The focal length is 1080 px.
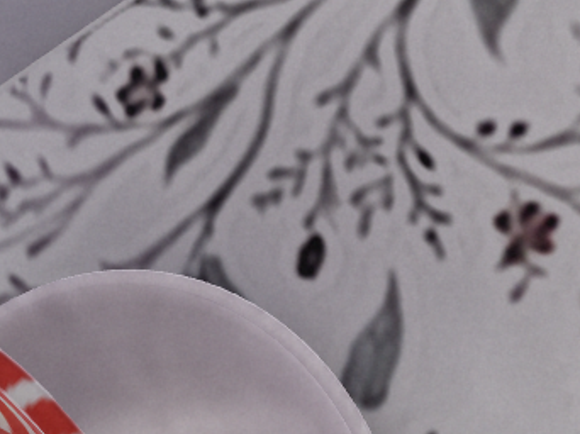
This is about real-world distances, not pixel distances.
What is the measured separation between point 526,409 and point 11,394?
0.495 ft

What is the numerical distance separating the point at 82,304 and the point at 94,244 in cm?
7.5

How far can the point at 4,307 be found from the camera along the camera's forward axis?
208 mm

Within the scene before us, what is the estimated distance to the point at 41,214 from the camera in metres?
0.293

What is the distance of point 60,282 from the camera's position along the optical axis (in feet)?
0.673

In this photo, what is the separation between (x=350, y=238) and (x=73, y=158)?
86mm

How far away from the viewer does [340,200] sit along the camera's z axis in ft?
0.850

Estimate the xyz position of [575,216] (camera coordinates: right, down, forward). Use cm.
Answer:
(6.1, 0.0, 23.7)

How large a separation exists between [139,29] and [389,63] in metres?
0.074

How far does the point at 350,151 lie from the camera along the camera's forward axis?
0.860 ft

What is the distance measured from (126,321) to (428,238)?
0.074 m

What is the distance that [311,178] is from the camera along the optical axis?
0.264m

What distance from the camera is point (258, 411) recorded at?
0.227 m

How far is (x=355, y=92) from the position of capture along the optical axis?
0.875ft

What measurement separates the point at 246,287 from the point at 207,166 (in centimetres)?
3.5

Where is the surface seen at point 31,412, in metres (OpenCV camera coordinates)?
(-0.024, 0.018, 0.098)

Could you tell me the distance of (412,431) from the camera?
235 mm

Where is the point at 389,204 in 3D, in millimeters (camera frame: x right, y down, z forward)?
(23, -3, 254)
